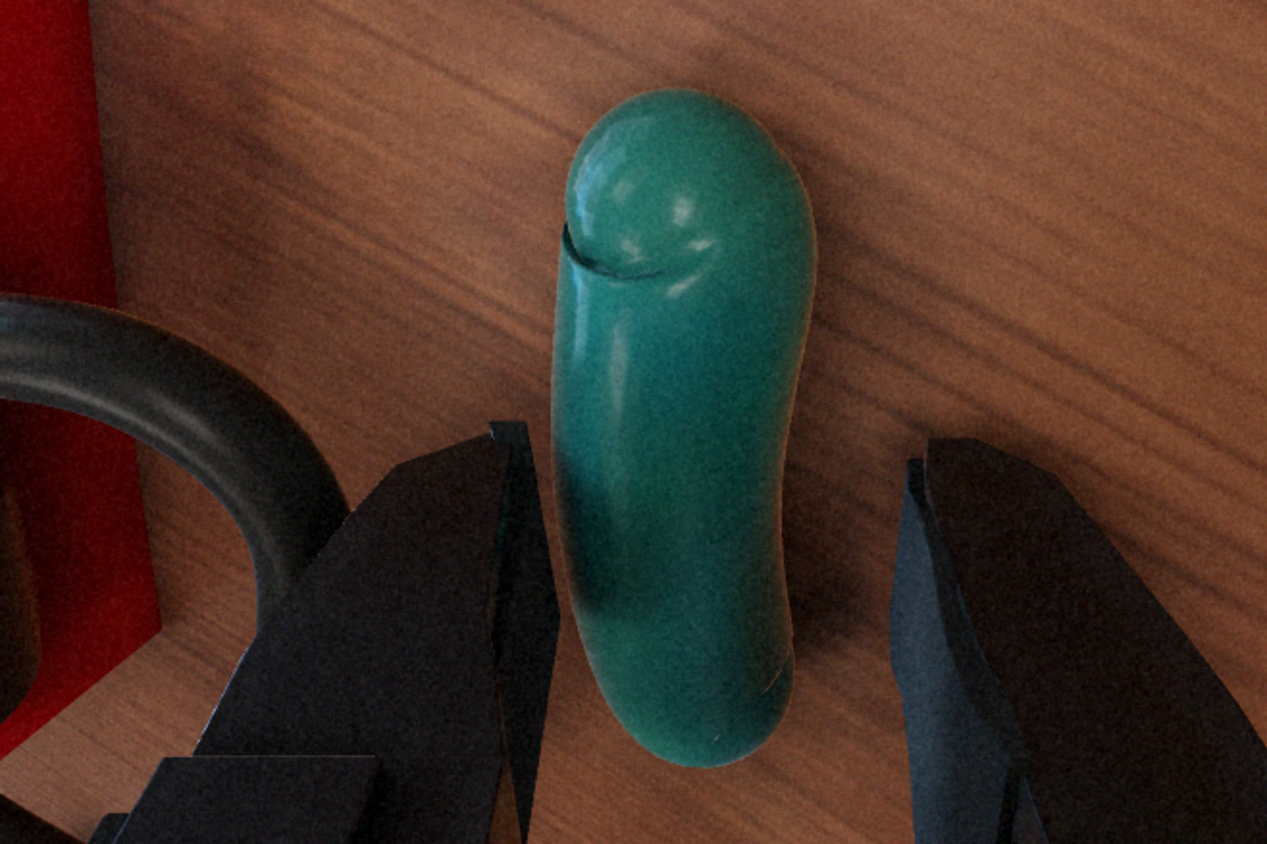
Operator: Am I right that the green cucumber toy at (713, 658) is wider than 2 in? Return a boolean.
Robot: False
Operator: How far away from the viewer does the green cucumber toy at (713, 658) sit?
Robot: About 4 in.
